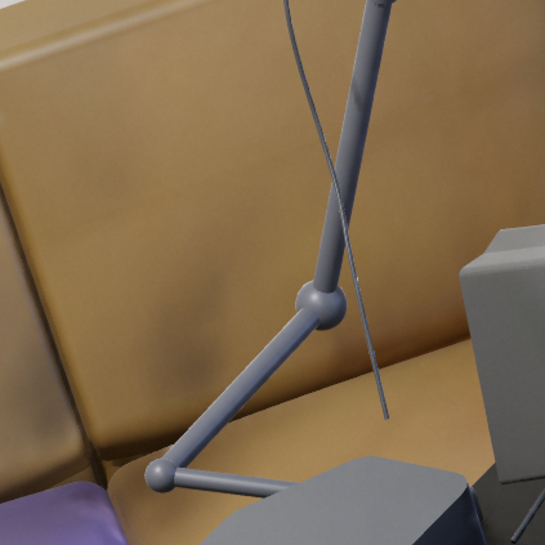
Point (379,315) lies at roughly 13.1 ft from the camera.
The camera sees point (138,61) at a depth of 12.8 ft.
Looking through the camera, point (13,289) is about 12.9 ft away.
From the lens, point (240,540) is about 9.9 ft away.
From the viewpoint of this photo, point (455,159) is 13.0 ft away.
